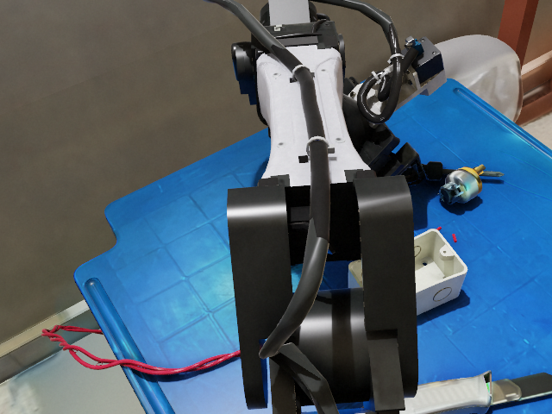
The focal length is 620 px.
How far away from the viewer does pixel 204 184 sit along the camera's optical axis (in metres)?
0.731

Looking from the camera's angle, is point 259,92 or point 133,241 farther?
point 133,241

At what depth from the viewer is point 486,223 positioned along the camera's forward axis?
2.188ft

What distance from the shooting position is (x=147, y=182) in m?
1.025

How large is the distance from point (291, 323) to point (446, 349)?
35.9 cm

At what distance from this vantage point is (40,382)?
3.580ft

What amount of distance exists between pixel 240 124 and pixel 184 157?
113mm

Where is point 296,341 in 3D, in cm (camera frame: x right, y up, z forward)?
(1.0, -6.9, 31.5)

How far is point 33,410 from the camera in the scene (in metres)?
1.058

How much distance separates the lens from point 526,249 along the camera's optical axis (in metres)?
0.642

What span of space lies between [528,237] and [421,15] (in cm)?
64.6

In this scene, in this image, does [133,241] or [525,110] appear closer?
[133,241]

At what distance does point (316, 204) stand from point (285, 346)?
0.072 meters

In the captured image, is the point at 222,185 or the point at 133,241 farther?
the point at 222,185

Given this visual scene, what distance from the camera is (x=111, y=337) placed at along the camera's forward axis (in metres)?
0.609

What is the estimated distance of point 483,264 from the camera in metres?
0.634

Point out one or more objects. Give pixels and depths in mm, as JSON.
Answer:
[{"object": "red twisted wires", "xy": [157, 372], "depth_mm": 570}]

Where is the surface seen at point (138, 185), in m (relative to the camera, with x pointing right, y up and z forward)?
(-0.227, 0.036, 1.017)
